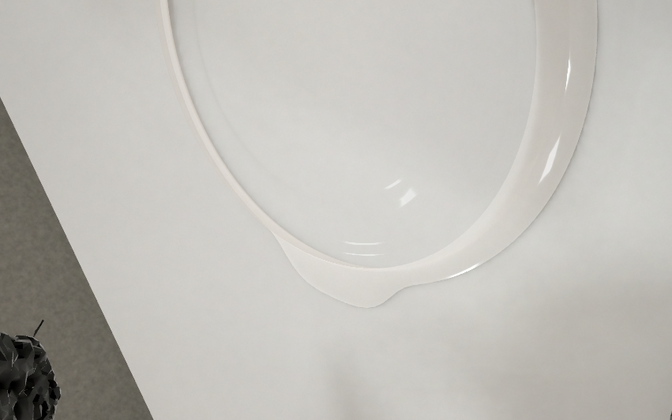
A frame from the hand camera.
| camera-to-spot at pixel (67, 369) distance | 345 millimeters |
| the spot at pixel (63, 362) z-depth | 344 millimeters |
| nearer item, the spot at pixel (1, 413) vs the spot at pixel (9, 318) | the spot at pixel (1, 413) |
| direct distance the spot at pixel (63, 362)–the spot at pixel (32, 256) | 56 millimeters |
